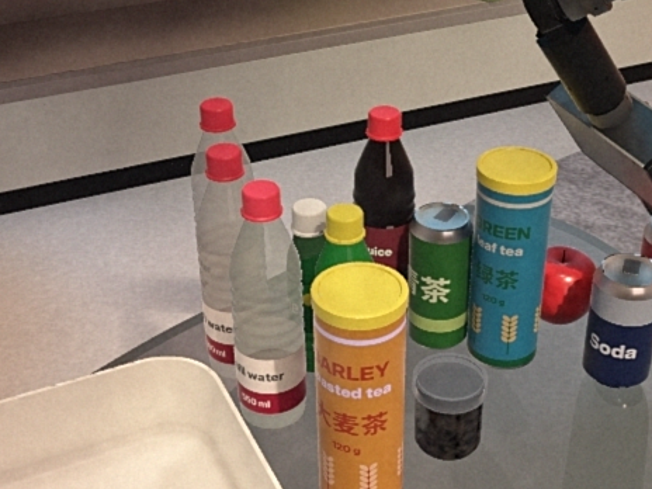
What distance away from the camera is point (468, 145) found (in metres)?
2.17

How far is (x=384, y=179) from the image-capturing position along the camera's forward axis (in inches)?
36.55

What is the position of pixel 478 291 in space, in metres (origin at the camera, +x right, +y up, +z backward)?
(0.136, -0.042, -0.920)

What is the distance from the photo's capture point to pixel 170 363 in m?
0.85

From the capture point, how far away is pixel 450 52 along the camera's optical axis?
2.16 metres

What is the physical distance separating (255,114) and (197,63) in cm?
16.8

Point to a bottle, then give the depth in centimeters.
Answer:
[271, 246], 79.7 centimeters

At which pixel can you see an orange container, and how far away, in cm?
(350, 437), 75.2 cm

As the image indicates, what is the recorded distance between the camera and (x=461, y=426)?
83.1cm

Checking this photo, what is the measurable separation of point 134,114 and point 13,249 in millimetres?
334

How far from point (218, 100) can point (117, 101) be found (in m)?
1.05

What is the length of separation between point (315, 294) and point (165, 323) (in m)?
0.99

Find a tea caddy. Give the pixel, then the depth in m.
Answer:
(519, 273), 0.890 m

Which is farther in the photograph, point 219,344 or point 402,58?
point 402,58

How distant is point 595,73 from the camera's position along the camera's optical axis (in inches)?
30.67

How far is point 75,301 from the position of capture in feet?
5.67

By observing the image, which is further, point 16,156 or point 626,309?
point 16,156

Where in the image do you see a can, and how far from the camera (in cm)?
(617, 366), 90.2 cm

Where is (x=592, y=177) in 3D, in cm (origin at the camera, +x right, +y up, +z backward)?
(52.9, 13.2, -203.3)

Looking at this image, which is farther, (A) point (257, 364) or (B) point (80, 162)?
(B) point (80, 162)

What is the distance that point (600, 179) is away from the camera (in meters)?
2.03
